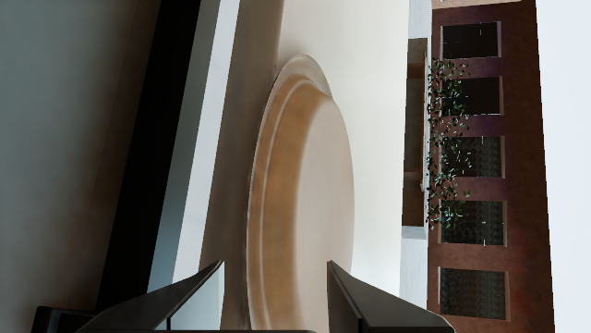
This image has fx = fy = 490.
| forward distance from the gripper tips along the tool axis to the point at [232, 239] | 69 mm. |
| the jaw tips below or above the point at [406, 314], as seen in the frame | Above. |
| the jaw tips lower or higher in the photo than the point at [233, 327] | Higher. |
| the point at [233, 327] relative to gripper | Left 24 mm, down 39 mm, forward 53 mm. |
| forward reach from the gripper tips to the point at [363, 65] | 390 mm. |
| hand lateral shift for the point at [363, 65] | Right 89 mm. |
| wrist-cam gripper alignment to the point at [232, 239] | Left 26 mm, up 3 mm. |
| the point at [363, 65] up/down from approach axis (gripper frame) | Up 158 mm. |
